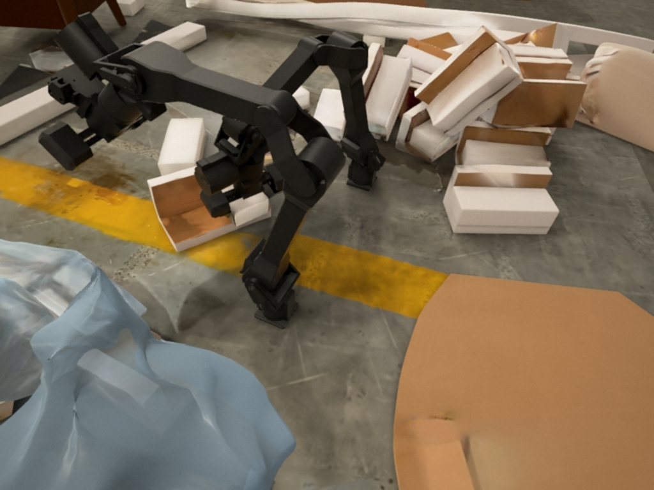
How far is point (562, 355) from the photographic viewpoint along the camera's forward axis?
31.03 inches

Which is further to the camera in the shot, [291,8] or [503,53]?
[291,8]

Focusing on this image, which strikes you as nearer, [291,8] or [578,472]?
[578,472]

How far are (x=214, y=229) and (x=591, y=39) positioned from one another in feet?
5.65

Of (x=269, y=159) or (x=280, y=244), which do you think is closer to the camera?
(x=280, y=244)

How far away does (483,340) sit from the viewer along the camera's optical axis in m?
0.80

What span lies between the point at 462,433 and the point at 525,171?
0.63 metres

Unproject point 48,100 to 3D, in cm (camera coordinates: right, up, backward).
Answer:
(-79.7, 41.5, -123.3)

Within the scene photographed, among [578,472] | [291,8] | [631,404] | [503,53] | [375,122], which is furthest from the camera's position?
[291,8]

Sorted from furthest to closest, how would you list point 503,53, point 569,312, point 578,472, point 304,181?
point 503,53, point 569,312, point 578,472, point 304,181

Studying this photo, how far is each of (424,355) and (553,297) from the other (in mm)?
327

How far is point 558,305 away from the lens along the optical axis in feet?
2.86

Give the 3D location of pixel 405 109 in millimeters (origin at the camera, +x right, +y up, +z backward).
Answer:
(245, 421, -1334)

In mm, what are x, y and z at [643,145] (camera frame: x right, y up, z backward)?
(973, 305, -1322)

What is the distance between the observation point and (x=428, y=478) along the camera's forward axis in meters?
0.62

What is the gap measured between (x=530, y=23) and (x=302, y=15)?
35.26 inches

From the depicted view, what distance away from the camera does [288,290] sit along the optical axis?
2.480 ft

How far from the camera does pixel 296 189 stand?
0.54 m

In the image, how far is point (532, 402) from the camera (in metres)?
0.72

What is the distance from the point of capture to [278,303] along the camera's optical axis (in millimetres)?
732

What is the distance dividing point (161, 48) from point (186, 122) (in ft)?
2.20

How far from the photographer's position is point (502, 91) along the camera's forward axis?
1.04m

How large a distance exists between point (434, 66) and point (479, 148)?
0.37 m
